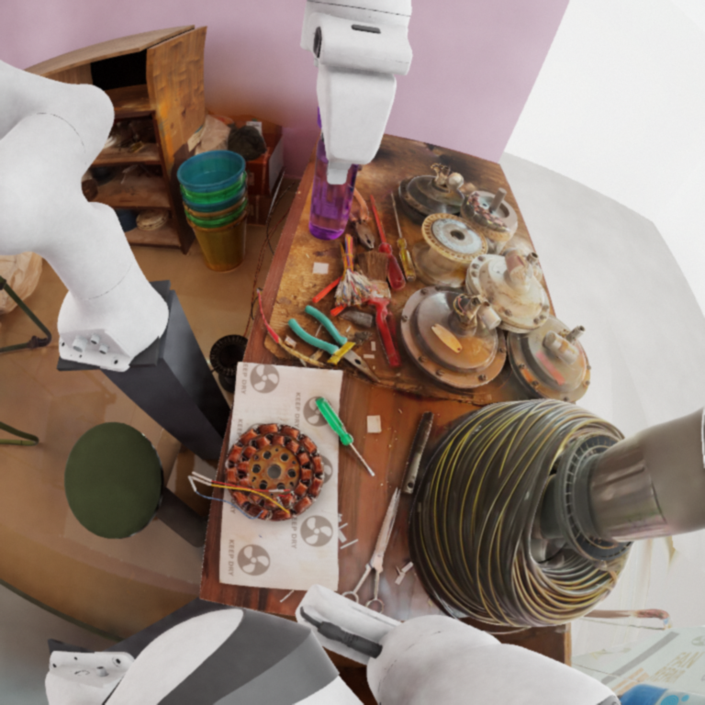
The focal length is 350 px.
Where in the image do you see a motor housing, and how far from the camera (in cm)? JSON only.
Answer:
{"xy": [493, 221], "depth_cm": 60.7}

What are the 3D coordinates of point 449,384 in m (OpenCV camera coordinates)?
(0.147, 0.048, 0.512)

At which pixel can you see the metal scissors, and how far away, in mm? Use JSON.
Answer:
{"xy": [392, 509], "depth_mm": 437}

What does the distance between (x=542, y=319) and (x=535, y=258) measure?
110 millimetres

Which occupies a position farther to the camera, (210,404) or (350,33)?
(210,404)

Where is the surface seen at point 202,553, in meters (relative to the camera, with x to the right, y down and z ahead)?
(-0.522, 0.697, 0.989)

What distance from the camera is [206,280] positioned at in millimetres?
1538

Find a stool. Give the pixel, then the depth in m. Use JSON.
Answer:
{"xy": [113, 475], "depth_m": 0.664}

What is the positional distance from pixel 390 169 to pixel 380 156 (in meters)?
0.07

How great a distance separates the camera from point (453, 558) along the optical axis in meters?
0.38

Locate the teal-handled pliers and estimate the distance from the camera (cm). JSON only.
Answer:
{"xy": [350, 360], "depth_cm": 53.1}

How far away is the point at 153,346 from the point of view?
49.4 centimetres

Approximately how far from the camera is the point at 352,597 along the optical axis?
1.230ft

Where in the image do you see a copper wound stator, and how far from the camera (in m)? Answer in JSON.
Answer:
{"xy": [238, 468], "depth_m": 0.416}

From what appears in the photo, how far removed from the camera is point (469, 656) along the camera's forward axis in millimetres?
115

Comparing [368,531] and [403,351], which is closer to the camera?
[368,531]

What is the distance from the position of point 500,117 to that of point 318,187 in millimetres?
1462

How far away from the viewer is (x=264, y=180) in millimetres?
1532

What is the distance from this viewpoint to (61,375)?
1185 mm

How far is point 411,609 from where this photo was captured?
0.37 m

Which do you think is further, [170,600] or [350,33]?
[170,600]

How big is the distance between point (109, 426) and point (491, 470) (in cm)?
85.8
